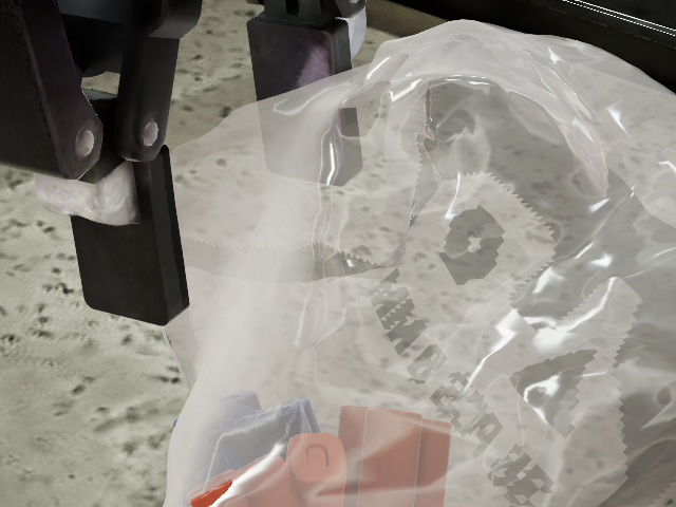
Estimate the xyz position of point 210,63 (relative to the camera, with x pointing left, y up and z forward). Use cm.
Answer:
(3.8, 5.6, 65.9)

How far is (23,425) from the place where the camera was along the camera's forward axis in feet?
1.674

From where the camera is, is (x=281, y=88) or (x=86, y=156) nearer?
(x=86, y=156)

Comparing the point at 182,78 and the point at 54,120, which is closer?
the point at 54,120

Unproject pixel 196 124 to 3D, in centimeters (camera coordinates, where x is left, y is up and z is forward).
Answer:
(4.0, 3.7, 62.9)

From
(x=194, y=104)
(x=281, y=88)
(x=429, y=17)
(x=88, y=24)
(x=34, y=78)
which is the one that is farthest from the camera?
(x=429, y=17)

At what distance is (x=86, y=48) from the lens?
1.409 feet

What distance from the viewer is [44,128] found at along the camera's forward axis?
1.296 feet

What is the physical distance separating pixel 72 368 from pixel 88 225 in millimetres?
94

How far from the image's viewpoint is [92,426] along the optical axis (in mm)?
510

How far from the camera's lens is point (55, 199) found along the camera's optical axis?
426mm

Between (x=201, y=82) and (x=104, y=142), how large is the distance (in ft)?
0.762

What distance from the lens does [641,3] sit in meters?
0.646

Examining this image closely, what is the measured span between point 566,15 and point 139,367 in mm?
202

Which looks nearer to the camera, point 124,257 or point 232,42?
point 124,257

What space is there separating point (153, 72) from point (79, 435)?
0.393 ft

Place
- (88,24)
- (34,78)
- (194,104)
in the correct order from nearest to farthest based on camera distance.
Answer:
1. (34,78)
2. (88,24)
3. (194,104)

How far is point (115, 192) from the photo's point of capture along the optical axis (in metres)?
0.424

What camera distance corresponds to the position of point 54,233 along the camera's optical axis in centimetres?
57.9

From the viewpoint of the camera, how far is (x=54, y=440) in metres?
0.506

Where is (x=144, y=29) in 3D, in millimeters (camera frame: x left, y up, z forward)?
(36, 42, 413)

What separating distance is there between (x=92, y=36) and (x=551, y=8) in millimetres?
268

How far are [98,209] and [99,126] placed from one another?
0.067 feet
